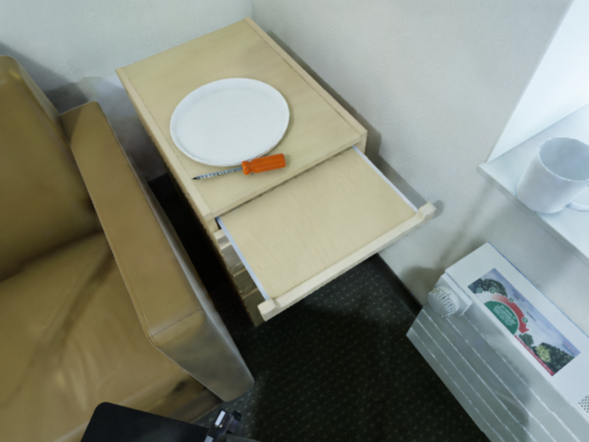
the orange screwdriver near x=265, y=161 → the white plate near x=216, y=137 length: 0.148 metres
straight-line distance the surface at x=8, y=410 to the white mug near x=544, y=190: 1.122 metres
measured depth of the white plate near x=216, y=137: 0.862 metres
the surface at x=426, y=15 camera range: 0.692 metres
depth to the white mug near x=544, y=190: 0.623 metres
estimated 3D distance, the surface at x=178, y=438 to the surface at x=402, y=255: 0.854 metres
